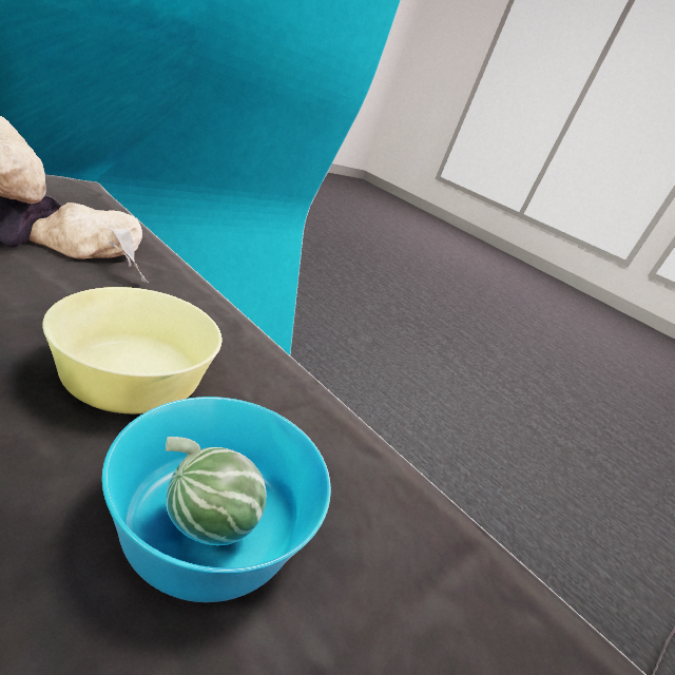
**Taking 50 cm as the threshold, is the yellow bowl at pixel (111, 327) beyond it from the camera? (yes/no)**
no

**I want to know how far the green striped sphere at pixel (231, 492) is from the camera.**
I'd estimate 22.9 cm.

**depth check: the point at (82, 449) vs the point at (478, 475), which is farther**
The point at (478, 475) sits farther back.

**What's the z-distance of the tan teddy bear at pixel (42, 228) from the camera?**
About 47.7 cm from the camera.

**Let me know the depth of the point at (423, 424).**
Its depth is about 144.7 cm.

**In terms of distance to the camera, which is greater: the point at (147, 52) or the point at (289, 478)?**
The point at (147, 52) is deeper.

**the camera and the point at (261, 575) more than 10 cm apart? (yes/no)**
yes

**Distance of the point at (55, 449) from the lens?**
Maybe 27.7 cm.

